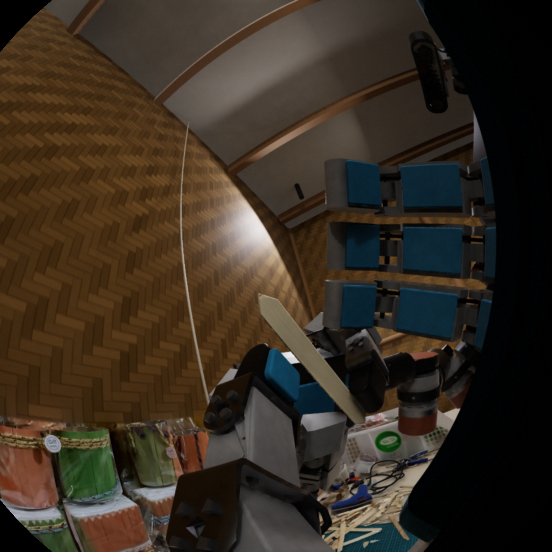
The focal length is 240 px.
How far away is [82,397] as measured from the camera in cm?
33.8

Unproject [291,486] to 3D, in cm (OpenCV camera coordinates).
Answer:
(0.5, 6.4, 5.5)

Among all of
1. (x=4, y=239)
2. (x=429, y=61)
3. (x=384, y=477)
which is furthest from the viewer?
(x=384, y=477)

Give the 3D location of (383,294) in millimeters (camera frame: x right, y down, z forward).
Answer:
(60, 10, 128)

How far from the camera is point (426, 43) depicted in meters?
0.194

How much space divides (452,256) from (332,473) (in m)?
0.177

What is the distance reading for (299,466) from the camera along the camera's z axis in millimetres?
134

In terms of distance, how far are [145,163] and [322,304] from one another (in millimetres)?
1566

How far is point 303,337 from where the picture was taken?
12.5cm

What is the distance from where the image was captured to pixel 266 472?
52 millimetres

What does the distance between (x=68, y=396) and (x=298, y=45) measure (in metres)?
1.667

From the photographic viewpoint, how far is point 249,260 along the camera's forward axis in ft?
4.238

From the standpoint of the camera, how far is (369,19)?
0.739 metres

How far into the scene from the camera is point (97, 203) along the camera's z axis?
542mm

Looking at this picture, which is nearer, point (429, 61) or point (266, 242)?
point (429, 61)

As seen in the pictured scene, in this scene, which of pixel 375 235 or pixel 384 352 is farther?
pixel 384 352

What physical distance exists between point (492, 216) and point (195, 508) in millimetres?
161

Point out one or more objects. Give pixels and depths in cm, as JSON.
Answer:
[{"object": "wide green pot", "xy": [93, 462], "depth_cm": 20.7}, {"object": "long popsicle stick", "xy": [348, 405], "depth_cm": 13.4}, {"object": "slim green pot", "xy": [152, 435], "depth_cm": 34.5}]
